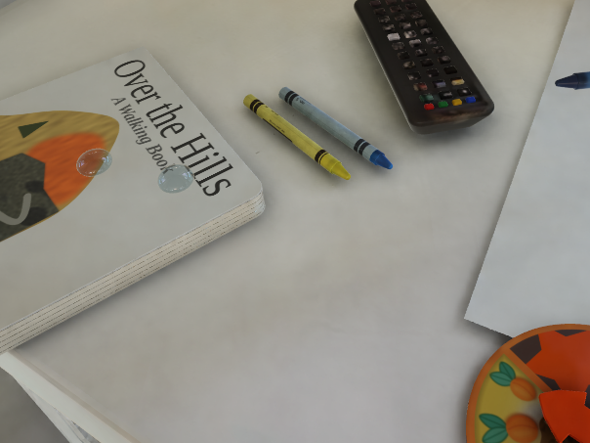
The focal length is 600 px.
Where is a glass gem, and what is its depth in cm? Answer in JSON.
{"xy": [182, 174], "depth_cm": 29.9}
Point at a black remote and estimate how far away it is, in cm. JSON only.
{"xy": [459, 98], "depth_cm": 33.8}
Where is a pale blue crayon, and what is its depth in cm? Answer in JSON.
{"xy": [322, 121], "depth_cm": 34.8}
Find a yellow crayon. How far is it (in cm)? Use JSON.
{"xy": [330, 166], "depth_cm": 32.1}
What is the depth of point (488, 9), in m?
0.438
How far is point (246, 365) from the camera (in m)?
0.249
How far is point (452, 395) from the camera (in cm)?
23.6
